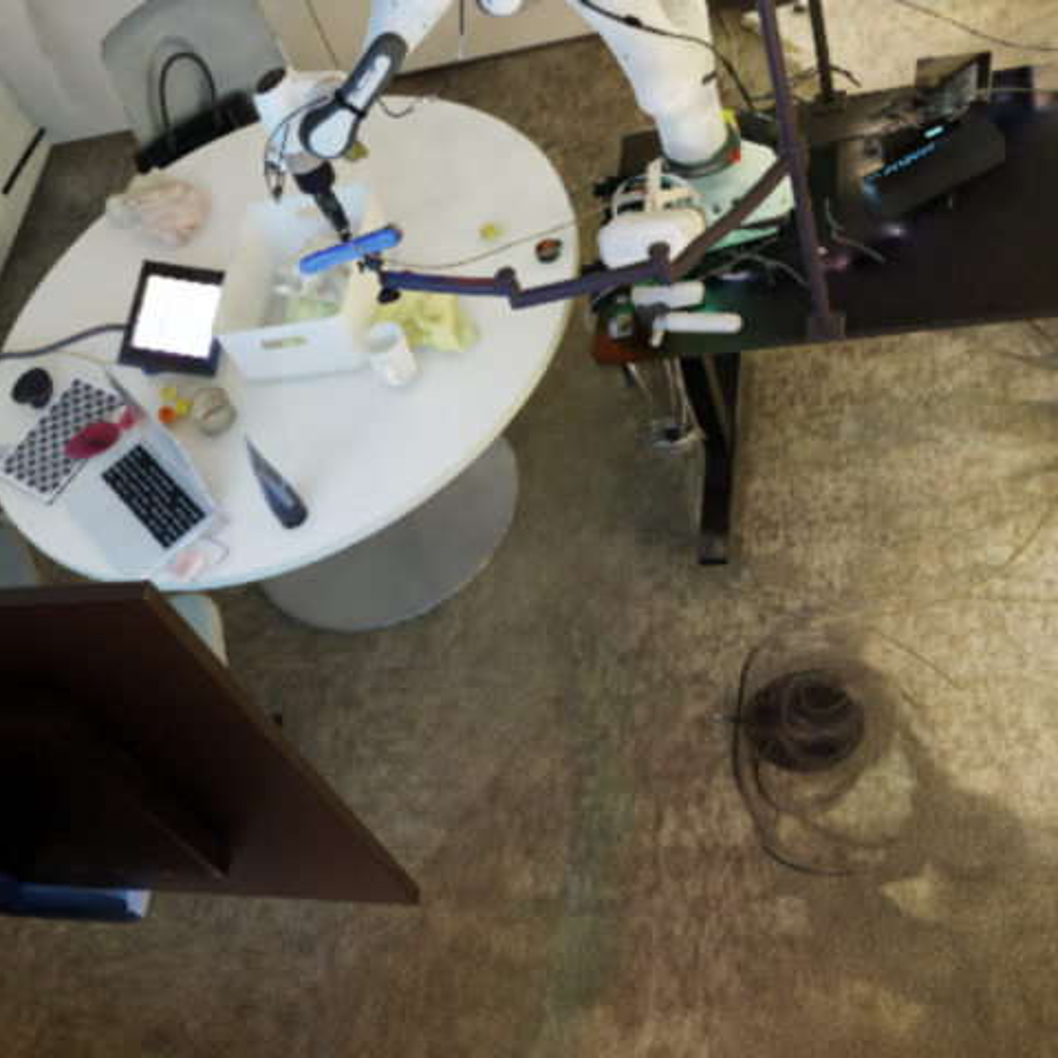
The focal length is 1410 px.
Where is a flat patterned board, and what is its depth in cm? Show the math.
Location: (49, 435)
Opposite edges: (20, 489), (107, 387)
Size in the image = sqrt((107 - 20)^2 + (489 - 387)^2) = 134 px
Actual size: about 29.2 cm
Distance from the camera = focal length * actual size / size in the image = 1410 * 29.2 / 134 = 307.3 cm
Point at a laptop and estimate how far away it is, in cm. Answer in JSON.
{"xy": [146, 486], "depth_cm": 281.8}
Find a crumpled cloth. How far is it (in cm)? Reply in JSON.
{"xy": [162, 208], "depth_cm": 328.4}
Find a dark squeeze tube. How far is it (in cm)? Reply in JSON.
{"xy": [281, 492], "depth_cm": 254.1}
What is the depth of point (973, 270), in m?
2.348
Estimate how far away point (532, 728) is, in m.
3.021
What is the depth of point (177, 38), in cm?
361.5
